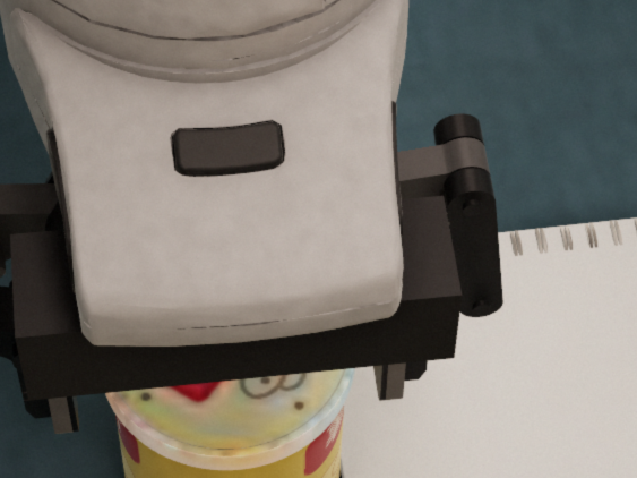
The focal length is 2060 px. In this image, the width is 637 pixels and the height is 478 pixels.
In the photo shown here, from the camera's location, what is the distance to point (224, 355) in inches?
16.88

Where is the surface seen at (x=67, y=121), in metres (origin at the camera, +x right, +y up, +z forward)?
(-0.048, 0.023, 0.404)

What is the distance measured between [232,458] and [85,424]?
0.368ft

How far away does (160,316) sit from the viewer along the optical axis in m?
0.396

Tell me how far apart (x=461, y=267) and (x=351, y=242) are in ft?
0.455

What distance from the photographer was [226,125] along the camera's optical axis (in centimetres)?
40.4

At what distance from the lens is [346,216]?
0.400 meters

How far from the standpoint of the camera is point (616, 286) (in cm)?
66.6

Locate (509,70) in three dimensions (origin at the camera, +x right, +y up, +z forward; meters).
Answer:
(0.067, 0.059, 0.720)

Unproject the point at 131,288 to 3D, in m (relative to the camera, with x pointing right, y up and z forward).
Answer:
(-0.035, -0.009, 0.394)

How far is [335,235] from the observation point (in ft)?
1.308

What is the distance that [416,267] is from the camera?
16.69 inches

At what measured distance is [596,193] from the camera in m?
0.695

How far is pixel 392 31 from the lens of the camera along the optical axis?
41.3 cm
